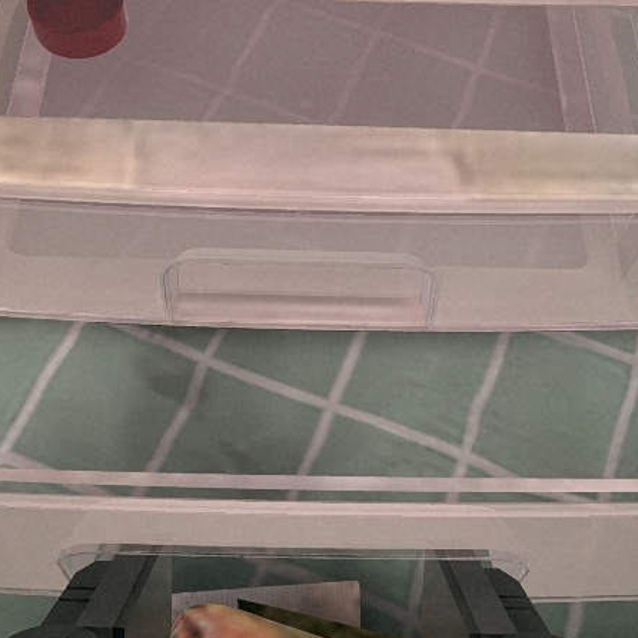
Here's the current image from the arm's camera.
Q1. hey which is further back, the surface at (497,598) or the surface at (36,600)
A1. The surface at (36,600)

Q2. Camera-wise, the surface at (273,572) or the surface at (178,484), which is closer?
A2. The surface at (178,484)

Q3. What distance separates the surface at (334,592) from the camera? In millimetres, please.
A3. About 221 mm

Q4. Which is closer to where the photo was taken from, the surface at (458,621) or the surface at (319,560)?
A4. The surface at (458,621)

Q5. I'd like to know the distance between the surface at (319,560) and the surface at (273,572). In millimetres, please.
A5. About 12 mm

